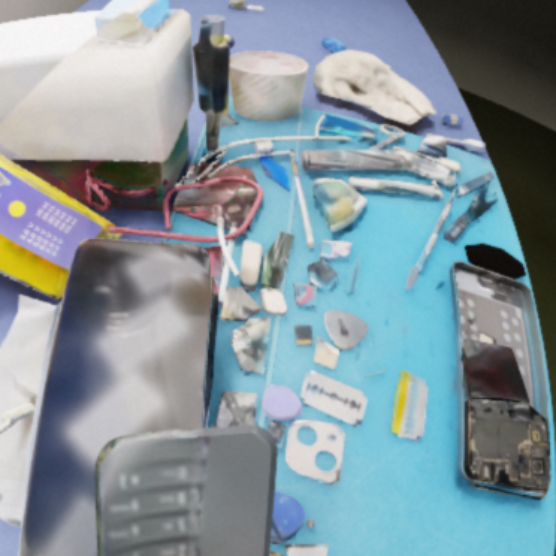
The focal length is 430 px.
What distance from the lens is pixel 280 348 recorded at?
270 mm

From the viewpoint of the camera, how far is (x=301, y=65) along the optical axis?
40.8 cm

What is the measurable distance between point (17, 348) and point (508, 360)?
1.112 feet

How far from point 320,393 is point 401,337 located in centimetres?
7.6

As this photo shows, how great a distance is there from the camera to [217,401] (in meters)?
0.243

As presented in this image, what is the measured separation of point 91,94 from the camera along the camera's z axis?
0.237 metres

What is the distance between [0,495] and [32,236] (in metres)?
0.160

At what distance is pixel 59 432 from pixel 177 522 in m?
0.097

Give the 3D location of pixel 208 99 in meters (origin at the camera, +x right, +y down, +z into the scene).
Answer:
(-0.047, -0.140, 0.317)

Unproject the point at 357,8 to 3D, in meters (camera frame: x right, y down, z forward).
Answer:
(0.181, -0.539, 0.755)

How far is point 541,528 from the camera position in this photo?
0.225m

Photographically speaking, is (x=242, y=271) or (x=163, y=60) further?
(x=242, y=271)

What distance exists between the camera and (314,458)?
0.229 m

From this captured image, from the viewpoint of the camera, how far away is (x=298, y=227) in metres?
0.336

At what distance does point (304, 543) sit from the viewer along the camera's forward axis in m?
0.201

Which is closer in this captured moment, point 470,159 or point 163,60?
point 163,60

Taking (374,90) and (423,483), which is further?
(374,90)
